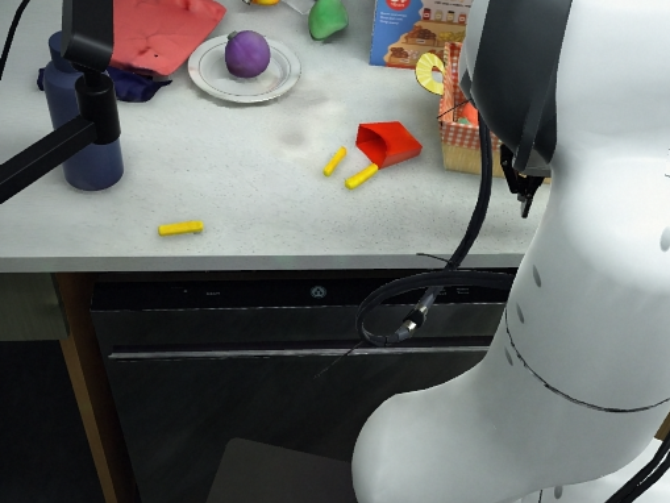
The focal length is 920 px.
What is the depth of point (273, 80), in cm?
132.5
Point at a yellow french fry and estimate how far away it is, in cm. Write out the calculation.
Pixel: (184, 227)
Endpoints: (158, 231), (202, 225)
Size in pixels = √((202 − 158)² + (231 − 225)²) = 44 px
Real size ≈ 5.2 cm
Depth = focal length × real size / size in pixels = 920 × 5.2 / 44 = 108.7 cm
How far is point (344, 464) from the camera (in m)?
1.07
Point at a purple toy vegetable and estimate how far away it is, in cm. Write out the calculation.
Pixel: (249, 50)
Endpoints: (248, 30), (248, 77)
Size in pixels = 77 − 30 = 47 px
Real size ≈ 6.5 cm
Depth = focal length × real size / size in pixels = 920 × 6.5 / 47 = 127.2 cm
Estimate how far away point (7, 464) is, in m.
1.81
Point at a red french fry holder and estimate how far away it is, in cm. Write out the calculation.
Pixel: (383, 141)
Endpoints: (368, 123), (402, 160)
Size in pixels = √((402 − 368)² + (160 − 123)²) = 50 px
Real size ≈ 6.8 cm
Depth = focal length × real size / size in pixels = 920 × 6.8 / 50 = 125.1 cm
